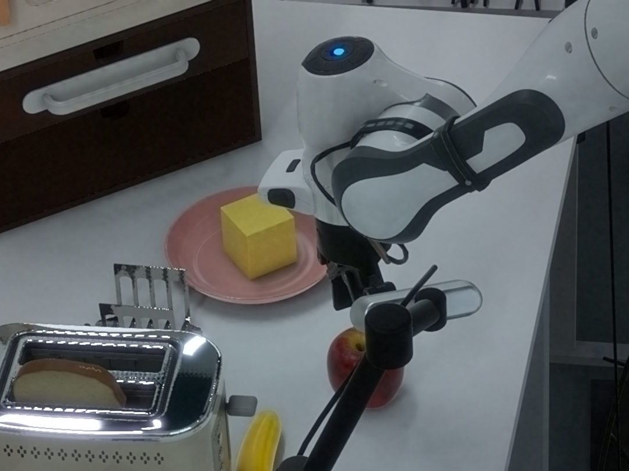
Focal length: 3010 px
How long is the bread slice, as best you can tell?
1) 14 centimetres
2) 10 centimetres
2) 10 centimetres

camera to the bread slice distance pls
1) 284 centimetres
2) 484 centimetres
1) 284 centimetres

